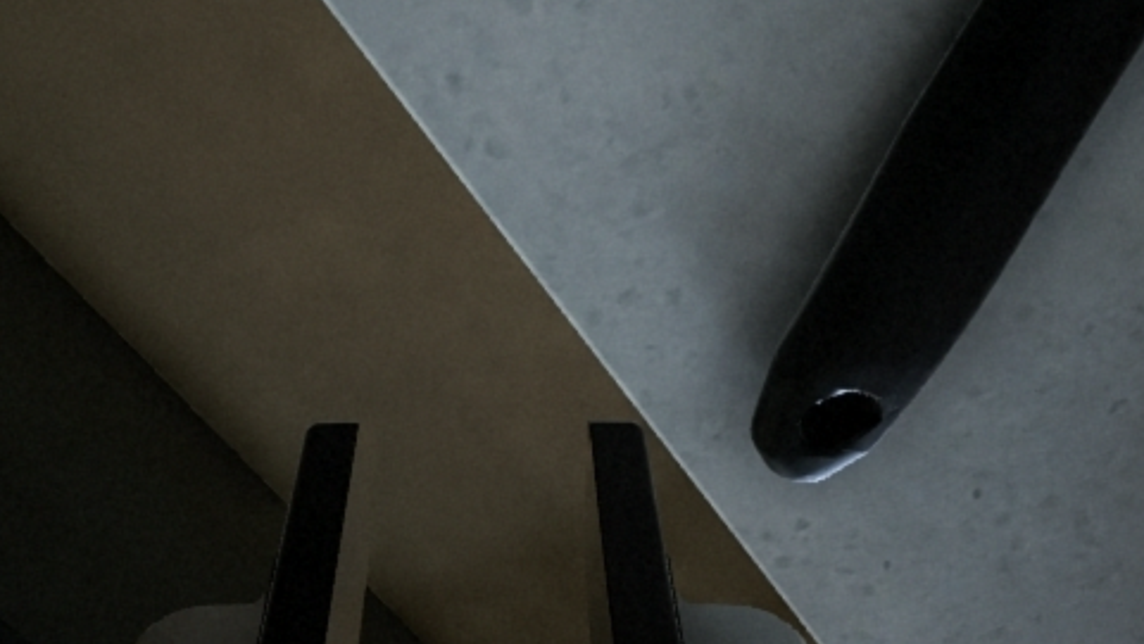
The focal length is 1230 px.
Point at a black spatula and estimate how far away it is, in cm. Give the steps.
Position in the image: (1071, 62)
Endpoints: (958, 35), (1093, 119)
Apparent span = sqrt((1093 - 958)^2 + (119 - 35)^2) = 159 px
Physical span ≈ 2.6 cm
Depth = focal length * physical span / apparent span = 1230 * 2.6 / 159 = 20.1 cm
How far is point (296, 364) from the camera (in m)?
0.486
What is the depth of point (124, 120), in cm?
43.3
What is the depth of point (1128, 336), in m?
0.241
